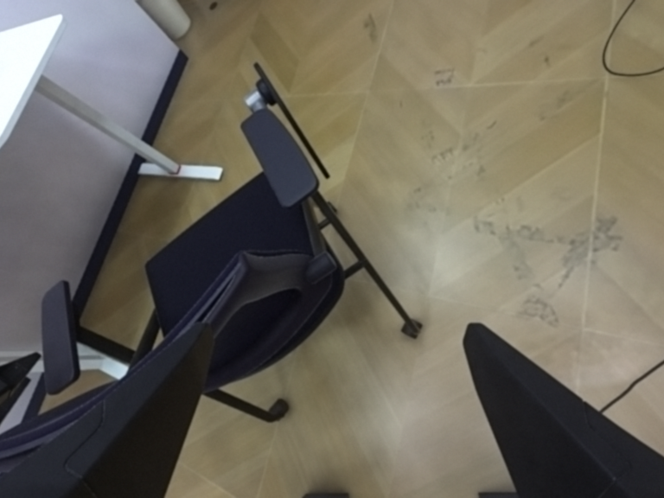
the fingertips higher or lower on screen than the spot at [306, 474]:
Higher
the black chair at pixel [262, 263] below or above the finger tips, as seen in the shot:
Above
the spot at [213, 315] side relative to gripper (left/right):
Left
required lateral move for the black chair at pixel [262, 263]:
Left
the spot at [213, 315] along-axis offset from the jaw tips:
0.146 metres
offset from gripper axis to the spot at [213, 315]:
0.112 metres to the left, then 0.126 metres down
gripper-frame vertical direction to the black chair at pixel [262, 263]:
Down
